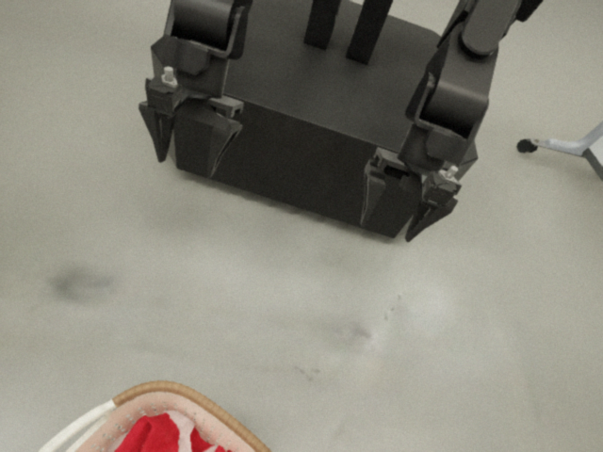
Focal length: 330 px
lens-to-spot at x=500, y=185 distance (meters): 0.987
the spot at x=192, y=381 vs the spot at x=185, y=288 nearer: spot at x=192, y=381
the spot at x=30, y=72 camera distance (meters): 0.808
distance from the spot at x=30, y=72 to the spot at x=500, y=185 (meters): 1.287
